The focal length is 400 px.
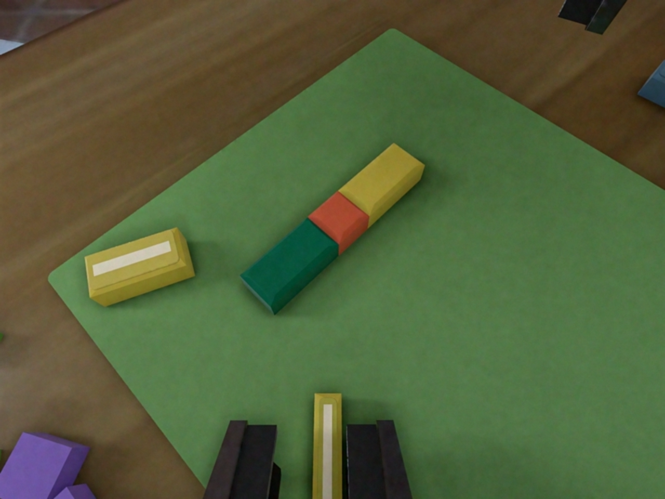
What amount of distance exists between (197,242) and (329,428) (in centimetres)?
8.3

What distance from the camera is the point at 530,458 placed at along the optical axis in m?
0.118

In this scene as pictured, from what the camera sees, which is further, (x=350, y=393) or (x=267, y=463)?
(x=350, y=393)

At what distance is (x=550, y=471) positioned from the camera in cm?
11.7

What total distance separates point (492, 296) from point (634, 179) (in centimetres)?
8.4

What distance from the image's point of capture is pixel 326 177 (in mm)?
163

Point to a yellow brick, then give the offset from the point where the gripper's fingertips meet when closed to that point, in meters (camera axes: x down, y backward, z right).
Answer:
[332,481], offset (0.008, -0.002, 0.005)

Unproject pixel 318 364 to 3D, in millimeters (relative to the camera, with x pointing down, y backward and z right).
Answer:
(38, -130, -5)

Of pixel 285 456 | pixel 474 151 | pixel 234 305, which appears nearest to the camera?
pixel 285 456

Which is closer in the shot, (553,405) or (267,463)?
(267,463)

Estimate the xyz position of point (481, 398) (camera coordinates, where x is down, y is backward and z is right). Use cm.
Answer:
(4.7, -12.6, 4.7)

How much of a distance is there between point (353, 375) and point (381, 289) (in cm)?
3.1

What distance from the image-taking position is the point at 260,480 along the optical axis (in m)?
0.087

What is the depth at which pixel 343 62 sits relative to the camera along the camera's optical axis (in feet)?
0.632

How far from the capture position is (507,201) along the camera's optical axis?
158mm

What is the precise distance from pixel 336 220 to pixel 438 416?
72 mm

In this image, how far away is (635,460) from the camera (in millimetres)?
118

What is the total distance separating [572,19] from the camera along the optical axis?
10.2cm
